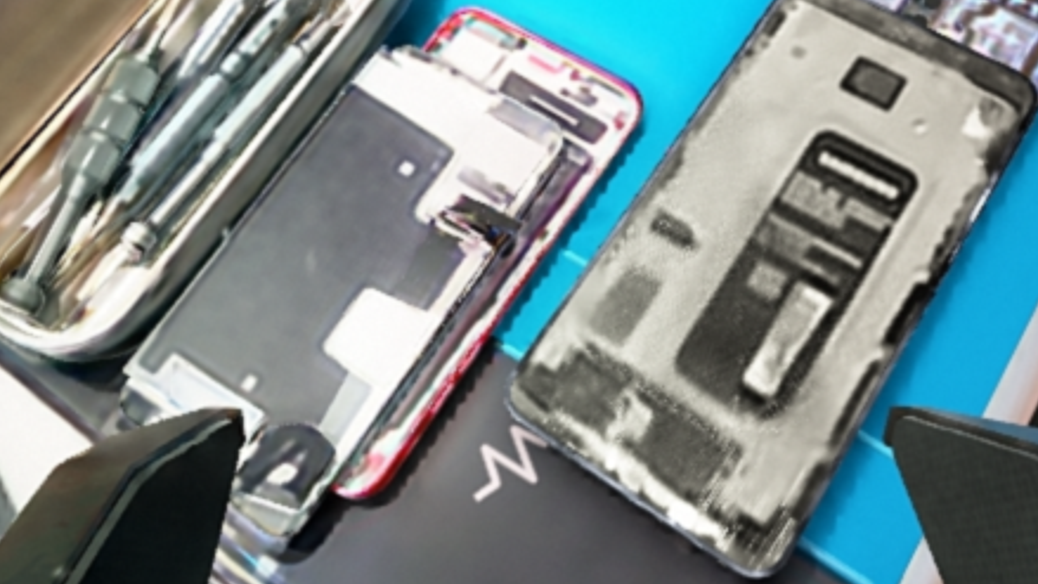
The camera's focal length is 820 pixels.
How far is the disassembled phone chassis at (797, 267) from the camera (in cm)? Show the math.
Real size ≈ 7.4 cm
Endpoints: (657, 170), (906, 342)
Size in the image = √((906 - 657)² + (342 - 170)²) = 303 px
Depth = focal length · real size / size in the image = 820 · 7.4 / 303 = 20.0 cm
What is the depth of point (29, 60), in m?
0.224
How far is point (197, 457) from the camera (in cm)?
8.9
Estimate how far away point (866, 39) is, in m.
0.232
